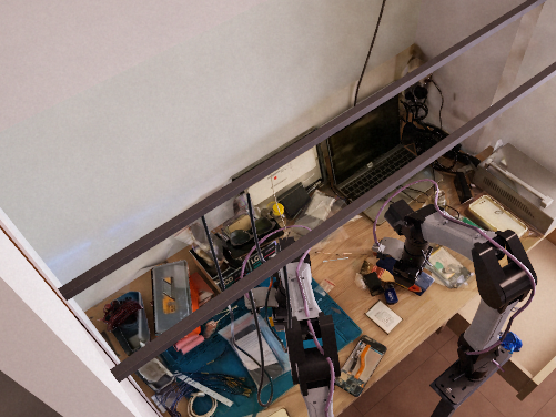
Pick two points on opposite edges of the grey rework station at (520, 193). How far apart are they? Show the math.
True size ≈ 16.2 cm
Edges: (509, 209), (542, 165)
Size in the image = √((542 - 509)² + (209 - 165)²) = 55 px
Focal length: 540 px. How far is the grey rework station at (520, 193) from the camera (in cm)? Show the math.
Depth = focal length × true size / size in the image = 540 × 16.2 / 55 = 159.1 cm
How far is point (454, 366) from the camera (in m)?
1.328
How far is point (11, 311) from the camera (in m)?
0.361
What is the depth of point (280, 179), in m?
1.552
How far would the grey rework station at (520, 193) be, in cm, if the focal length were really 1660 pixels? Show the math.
Depth = focal length × true size / size in the image = 1660 × 16.2 / 55 = 488.9 cm
